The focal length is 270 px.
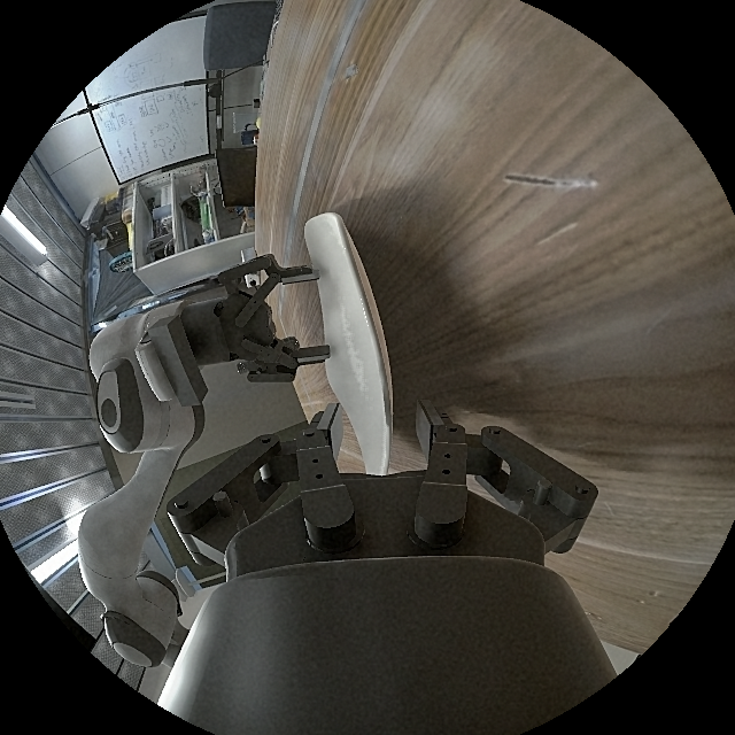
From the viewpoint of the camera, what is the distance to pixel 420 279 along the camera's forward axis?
0.154 m

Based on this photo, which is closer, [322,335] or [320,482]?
[320,482]

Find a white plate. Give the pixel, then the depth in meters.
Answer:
(365,381), 0.237 meters

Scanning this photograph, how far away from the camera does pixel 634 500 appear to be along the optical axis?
6.5 cm

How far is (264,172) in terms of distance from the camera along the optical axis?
396 millimetres

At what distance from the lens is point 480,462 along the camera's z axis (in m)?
0.104

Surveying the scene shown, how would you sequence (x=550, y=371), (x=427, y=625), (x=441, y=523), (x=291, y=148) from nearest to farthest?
(x=427, y=625)
(x=441, y=523)
(x=550, y=371)
(x=291, y=148)

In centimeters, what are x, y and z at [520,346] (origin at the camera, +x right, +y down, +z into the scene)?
(6.8, -0.9, 10.8)

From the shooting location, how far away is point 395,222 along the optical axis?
0.153m

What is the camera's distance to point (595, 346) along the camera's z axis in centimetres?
7.5

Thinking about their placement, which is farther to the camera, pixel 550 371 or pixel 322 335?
pixel 322 335

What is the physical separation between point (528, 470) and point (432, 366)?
0.342 feet

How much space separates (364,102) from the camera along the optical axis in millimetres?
122

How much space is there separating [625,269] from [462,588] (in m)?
0.097

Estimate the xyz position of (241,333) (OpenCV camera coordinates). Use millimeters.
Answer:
(-138, -37, 278)

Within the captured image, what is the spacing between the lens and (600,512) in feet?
0.269

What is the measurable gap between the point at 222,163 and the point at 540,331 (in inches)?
38.46

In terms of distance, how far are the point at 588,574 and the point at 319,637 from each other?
174 millimetres
